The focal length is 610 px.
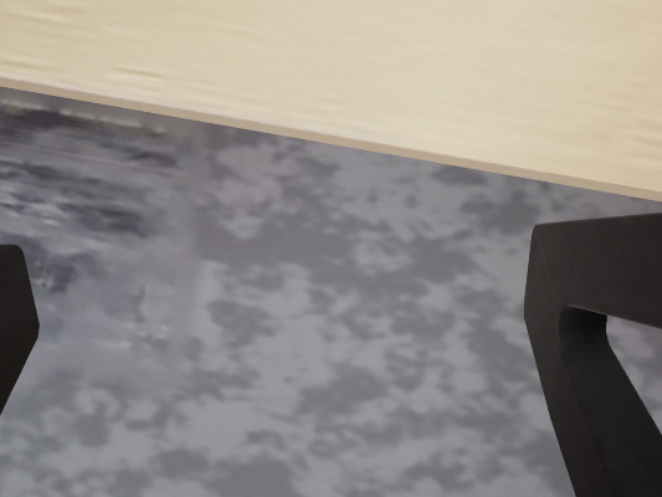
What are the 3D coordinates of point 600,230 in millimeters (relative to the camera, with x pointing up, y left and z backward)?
(2, -27, -61)

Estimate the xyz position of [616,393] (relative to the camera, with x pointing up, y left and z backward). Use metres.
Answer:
(-0.016, -0.032, -0.067)

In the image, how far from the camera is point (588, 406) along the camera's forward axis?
0.066m

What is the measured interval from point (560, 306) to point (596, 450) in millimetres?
17

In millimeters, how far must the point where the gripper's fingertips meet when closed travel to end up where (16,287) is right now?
36

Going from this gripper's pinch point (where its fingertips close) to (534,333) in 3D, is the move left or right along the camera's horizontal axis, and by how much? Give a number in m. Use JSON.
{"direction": "right", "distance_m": 0.035}

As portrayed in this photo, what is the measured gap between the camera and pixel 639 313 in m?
0.053

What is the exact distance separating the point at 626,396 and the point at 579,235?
0.062ft

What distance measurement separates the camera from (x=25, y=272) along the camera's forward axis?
8.8 centimetres

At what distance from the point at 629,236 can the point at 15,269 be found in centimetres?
7.7

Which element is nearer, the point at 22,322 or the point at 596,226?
the point at 596,226

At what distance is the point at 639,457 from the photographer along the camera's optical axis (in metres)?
0.061

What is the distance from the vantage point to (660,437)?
6.3cm

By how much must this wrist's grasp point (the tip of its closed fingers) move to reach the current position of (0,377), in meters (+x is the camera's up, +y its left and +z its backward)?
(-0.013, 0.036, 0.006)

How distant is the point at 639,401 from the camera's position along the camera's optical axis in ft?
0.216

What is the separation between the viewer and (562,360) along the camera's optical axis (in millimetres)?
71

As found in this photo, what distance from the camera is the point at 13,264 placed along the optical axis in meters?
0.085

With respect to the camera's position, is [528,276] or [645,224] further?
[528,276]

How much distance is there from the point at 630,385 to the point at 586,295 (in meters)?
0.013

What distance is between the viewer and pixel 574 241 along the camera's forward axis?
0.067 metres

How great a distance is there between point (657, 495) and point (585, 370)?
0.049 feet

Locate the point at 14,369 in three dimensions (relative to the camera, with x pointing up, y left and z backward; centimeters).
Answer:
(-1.7, 4.3, -8.5)

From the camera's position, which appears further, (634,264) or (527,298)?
(527,298)
